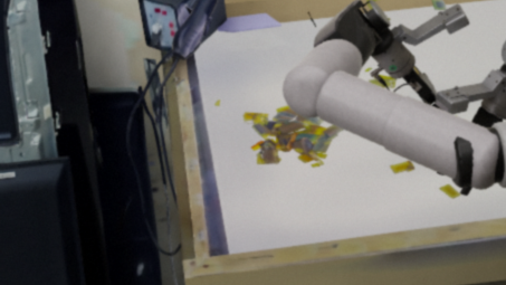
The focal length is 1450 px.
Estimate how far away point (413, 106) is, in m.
2.199
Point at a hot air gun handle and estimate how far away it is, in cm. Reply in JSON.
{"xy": [194, 31], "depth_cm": 288.1}
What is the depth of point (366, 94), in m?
2.225
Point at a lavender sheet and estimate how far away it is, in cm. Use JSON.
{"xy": [234, 25], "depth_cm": 305.3}
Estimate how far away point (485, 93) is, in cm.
250.3
